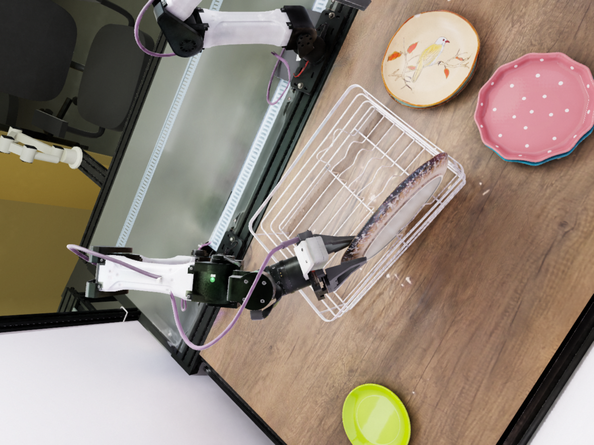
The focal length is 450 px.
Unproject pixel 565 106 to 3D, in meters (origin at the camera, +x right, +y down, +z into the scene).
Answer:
(0.470, -0.204, 0.793)

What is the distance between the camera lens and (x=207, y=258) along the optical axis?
3.644ft

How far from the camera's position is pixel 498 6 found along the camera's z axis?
89.3 cm

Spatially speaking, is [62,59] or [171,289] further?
[62,59]

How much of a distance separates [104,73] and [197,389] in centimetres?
160.9

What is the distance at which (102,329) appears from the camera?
1295 millimetres

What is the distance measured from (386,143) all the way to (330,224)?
8.80 inches

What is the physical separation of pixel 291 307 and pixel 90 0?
161.9cm

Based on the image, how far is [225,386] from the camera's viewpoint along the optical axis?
126.1cm

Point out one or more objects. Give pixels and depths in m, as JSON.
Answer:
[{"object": "small lime green plate", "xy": [366, 418], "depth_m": 0.965}, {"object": "white wire dish rack", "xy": [379, 109], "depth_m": 0.958}, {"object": "pink polka dot plate", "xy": [552, 85], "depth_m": 0.805}, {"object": "beige plate", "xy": [421, 43], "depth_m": 0.956}]

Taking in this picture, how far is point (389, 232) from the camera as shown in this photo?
818 millimetres

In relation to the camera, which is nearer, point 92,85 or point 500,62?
point 500,62

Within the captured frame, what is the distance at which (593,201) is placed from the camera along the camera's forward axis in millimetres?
777

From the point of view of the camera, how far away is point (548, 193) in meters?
0.82

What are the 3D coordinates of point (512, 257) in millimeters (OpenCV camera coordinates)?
(400, 66, 840)

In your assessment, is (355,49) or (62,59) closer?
(355,49)

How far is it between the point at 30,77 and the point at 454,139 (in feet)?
6.50

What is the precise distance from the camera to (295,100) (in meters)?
1.15
